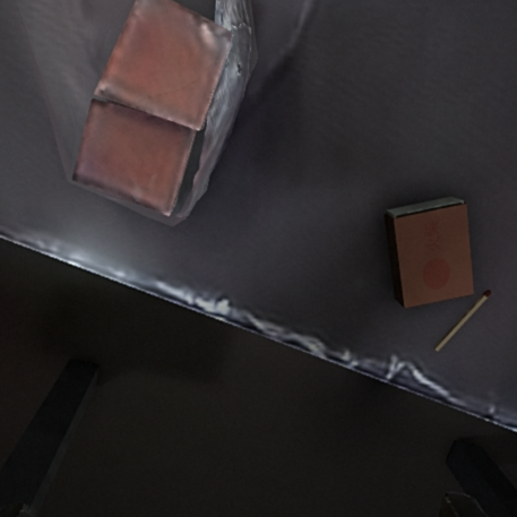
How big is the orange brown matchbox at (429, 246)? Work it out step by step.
True size ≈ 5.0 cm
Edges: (424, 202), (437, 301)
Size in pixels = √((437 - 424)² + (301 - 202)²) = 100 px
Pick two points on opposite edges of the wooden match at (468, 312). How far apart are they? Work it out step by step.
True size ≈ 4.3 cm
Edges: (435, 349), (490, 289)
Size in pixels = √((490 - 435)² + (349 - 289)²) = 81 px
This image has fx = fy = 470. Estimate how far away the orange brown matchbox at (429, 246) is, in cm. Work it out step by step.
Distance from the camera = focal length × true size / size in pixels = 470 × 5.0 / 100 = 23.5 cm
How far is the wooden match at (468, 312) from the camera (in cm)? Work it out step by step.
Distance from the camera = focal length × true size / size in pixels = 470 × 4.3 / 81 = 25.0 cm
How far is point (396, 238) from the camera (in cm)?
22.4
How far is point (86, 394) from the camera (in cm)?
64.0
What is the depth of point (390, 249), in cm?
23.5
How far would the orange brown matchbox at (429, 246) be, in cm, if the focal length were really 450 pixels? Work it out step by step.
Distance from the camera = focal length × true size / size in pixels = 450 × 5.0 / 100 = 22.5 cm
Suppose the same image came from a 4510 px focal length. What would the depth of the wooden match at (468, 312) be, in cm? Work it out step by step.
Distance from the camera = focal length × true size / size in pixels = 4510 × 4.3 / 81 = 239.4 cm
